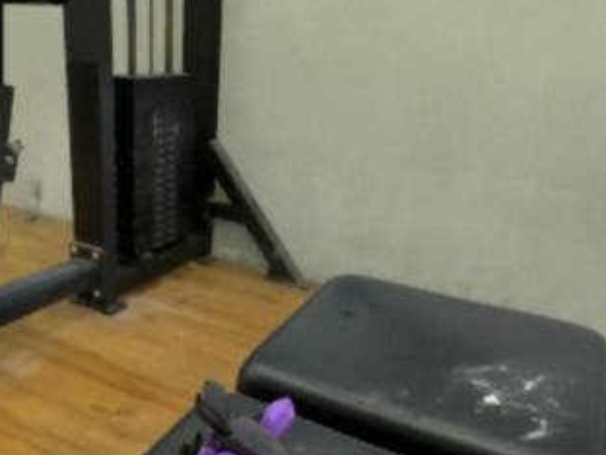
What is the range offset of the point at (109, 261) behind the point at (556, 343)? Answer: Approx. 0.94 m
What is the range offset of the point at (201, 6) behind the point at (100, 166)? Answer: Approx. 0.31 m
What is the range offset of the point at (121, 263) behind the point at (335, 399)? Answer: Approx. 1.11 m
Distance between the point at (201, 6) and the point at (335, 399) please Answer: Approx. 1.46 m
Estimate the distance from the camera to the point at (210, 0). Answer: Approx. 1.62 m
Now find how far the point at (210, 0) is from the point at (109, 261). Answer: Approx. 0.75 m
